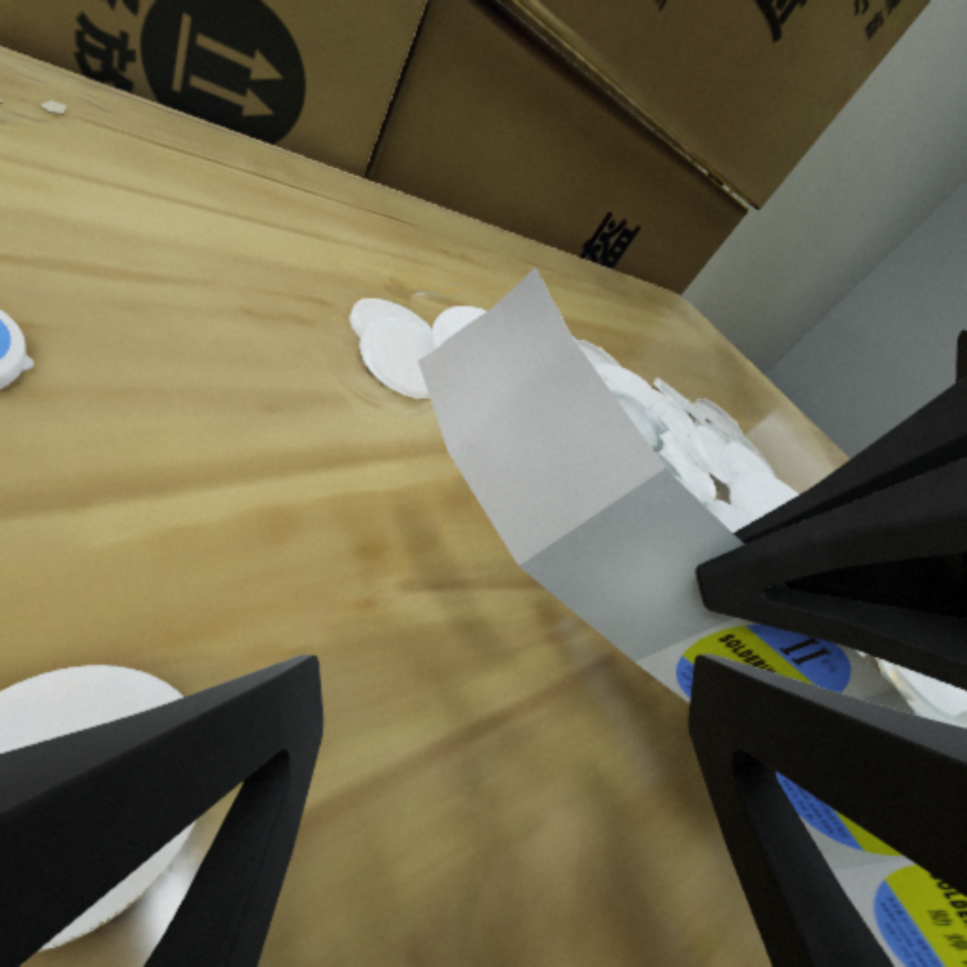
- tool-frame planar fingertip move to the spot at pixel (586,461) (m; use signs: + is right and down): (+0.023, -0.026)
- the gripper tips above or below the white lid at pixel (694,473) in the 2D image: below
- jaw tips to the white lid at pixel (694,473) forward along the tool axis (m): 0.251
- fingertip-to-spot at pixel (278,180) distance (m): 0.423
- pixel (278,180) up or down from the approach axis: up
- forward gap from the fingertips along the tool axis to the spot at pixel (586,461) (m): 0.060
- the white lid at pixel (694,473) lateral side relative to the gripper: right
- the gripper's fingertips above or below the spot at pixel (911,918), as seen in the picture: above
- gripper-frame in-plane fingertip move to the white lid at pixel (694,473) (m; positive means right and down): (+0.128, +0.019)
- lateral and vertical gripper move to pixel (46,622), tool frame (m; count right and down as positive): (-0.117, +0.015)
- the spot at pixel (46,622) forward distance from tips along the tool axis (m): 0.050
